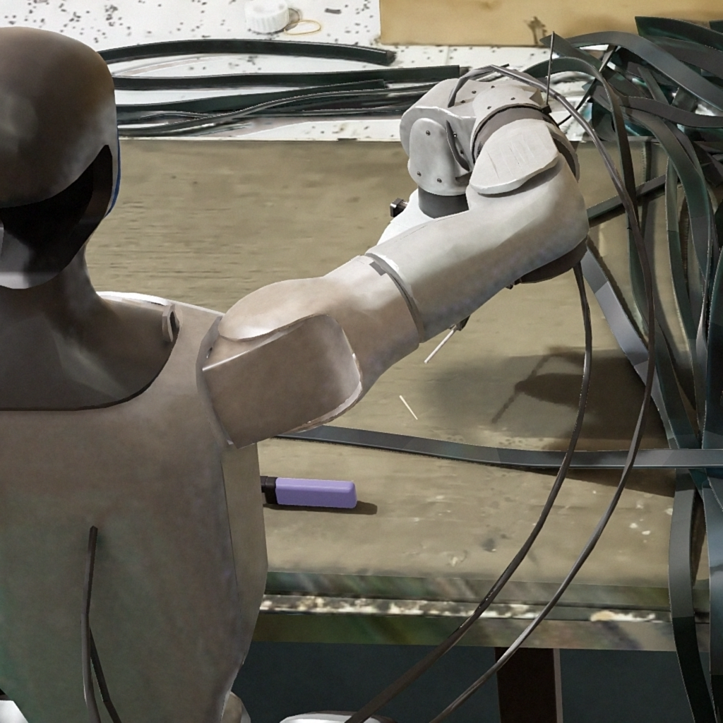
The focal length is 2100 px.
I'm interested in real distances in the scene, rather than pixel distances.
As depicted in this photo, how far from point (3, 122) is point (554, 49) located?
92.0 cm

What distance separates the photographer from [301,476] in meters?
1.584

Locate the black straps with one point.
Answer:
(362, 82)

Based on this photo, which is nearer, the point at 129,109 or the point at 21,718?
the point at 21,718

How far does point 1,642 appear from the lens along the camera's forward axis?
1338mm

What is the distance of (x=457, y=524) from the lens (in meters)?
1.535

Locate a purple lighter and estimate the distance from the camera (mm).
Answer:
(345, 493), 1542 mm

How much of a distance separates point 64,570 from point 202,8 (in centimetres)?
92.6

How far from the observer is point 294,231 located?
5.868 feet

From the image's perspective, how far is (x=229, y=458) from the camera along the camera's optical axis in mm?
1262

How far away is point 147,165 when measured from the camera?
187.2 centimetres

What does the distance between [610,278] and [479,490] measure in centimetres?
25.1

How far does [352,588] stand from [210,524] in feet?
0.939

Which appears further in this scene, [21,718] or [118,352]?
[21,718]

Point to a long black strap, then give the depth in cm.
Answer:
[693, 667], 147.7 cm

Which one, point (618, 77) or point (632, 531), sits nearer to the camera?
point (632, 531)

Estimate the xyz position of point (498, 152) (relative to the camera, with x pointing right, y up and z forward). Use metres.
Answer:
(0.087, 0.133, 1.335)

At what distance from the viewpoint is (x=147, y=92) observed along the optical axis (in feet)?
6.513

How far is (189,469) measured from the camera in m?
1.229

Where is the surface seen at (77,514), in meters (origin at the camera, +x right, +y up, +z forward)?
(-0.169, -0.091, 1.251)
